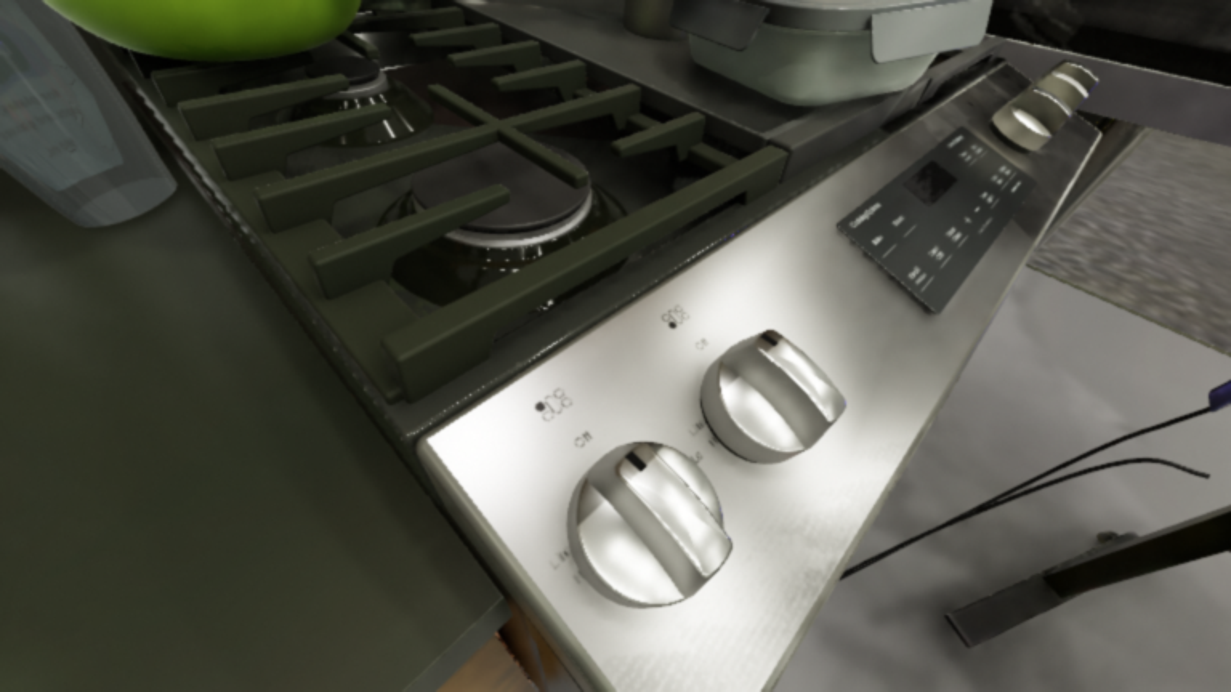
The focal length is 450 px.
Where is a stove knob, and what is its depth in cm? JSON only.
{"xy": [632, 521], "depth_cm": 13.1}
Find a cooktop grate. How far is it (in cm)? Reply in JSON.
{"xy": [326, 261], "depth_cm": 17.2}
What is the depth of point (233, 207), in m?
0.224
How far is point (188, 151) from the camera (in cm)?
25.7
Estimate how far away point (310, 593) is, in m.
0.188
